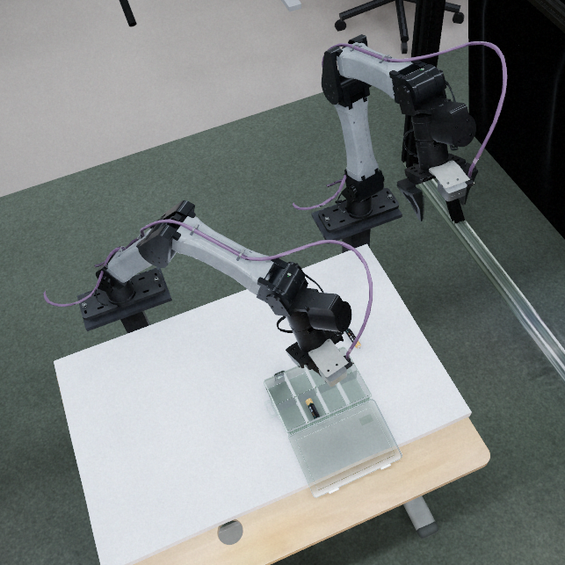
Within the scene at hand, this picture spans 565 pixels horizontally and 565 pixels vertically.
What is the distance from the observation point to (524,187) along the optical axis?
8.641ft

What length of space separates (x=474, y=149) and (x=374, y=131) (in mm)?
436

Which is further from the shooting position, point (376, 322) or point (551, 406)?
point (551, 406)

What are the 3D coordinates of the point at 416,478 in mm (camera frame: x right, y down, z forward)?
(273, 397, 1353)

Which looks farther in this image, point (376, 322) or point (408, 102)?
point (376, 322)

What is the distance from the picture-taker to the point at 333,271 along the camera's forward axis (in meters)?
1.641

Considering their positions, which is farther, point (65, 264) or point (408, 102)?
point (65, 264)

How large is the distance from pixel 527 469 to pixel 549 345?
43.0 cm

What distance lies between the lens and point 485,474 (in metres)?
2.016

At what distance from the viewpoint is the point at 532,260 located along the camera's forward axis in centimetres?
246.3

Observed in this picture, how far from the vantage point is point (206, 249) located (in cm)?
120.2

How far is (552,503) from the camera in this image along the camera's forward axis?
6.401 ft

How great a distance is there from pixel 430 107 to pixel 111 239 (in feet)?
5.778

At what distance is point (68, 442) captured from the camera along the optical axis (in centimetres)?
218.4

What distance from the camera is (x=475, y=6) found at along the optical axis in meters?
2.330

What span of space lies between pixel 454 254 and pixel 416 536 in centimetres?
105.2

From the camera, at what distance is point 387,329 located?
1534mm

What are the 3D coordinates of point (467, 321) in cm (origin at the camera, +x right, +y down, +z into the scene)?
(64.6, 13.5, 233.3)

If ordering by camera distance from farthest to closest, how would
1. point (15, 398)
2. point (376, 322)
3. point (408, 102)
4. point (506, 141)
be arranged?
point (506, 141) → point (15, 398) → point (376, 322) → point (408, 102)

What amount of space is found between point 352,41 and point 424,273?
4.065 feet

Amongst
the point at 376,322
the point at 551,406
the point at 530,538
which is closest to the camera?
the point at 376,322

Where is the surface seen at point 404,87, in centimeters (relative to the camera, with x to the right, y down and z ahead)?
(21.7, -34.7, 118.9)

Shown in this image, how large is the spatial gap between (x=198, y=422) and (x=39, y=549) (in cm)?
91.3
